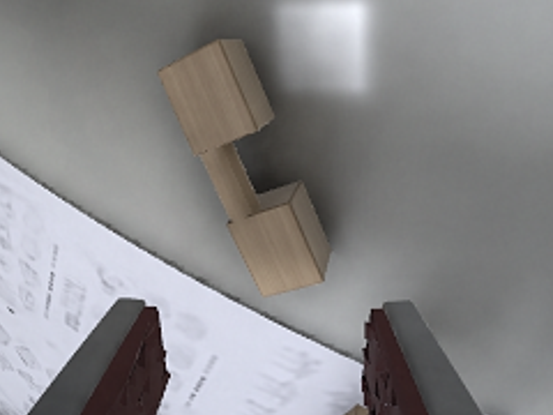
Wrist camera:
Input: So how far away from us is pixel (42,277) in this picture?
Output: Depth: 16.9 centimeters.
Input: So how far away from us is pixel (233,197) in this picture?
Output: Depth: 11.2 centimeters.
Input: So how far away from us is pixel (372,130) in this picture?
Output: Depth: 11.7 centimeters.
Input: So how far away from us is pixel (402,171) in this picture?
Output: Depth: 12.0 centimeters.
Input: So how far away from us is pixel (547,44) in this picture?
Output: Depth: 9.6 centimeters.
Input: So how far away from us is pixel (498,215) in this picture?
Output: Depth: 11.7 centimeters.
